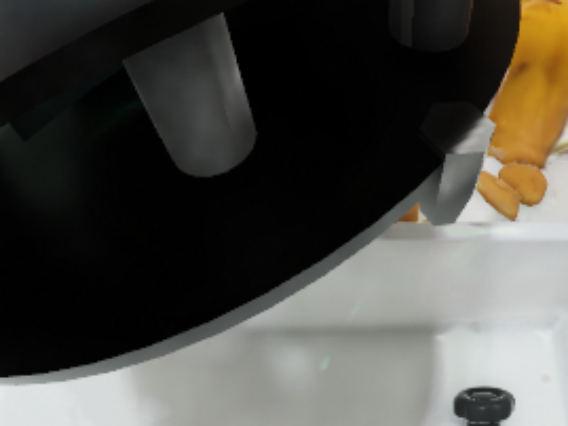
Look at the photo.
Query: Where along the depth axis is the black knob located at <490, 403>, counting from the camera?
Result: 0.229 m
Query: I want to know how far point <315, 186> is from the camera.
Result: 0.071 m
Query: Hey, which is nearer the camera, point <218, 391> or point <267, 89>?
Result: point <267, 89>
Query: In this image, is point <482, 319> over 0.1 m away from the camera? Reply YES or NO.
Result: YES
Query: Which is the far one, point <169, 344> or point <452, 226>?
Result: point <452, 226>
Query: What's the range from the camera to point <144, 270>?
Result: 0.068 m
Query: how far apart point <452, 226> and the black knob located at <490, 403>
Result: 0.096 m
